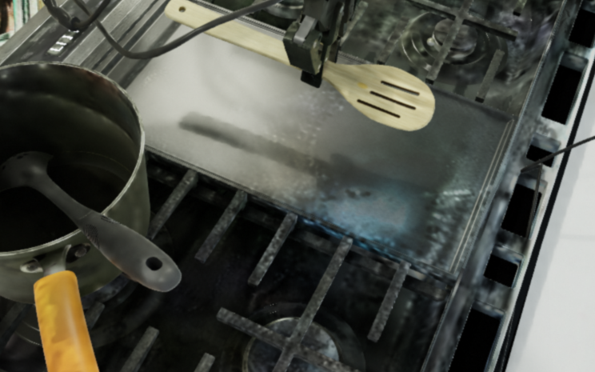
Checking: how far is the black stovetop at 305,354 from my camera right now? Give it in cm. Digits only.
59.3
What is the depth value of the dark grey utensil at 121,242? Give it in cm. Digits only.
43.1
Is the camera more than 30 cm away from the thin cable at 536,164? (yes/no)
yes
Tell me the distance between the camera and the wooden spatula at 349,78. Give it in cm. Digits only.
67.5
Can you measure the wooden spatula at 349,78 to the thin cable at 536,164? Give it in cm. Digits only.
21.4
For this image, determine the depth of the spot at pixel 379,18. Give it in cm. Digits only.
91.2
Which is further off, the spot at pixel 543,23 or the spot at pixel 530,296?
spot at pixel 543,23
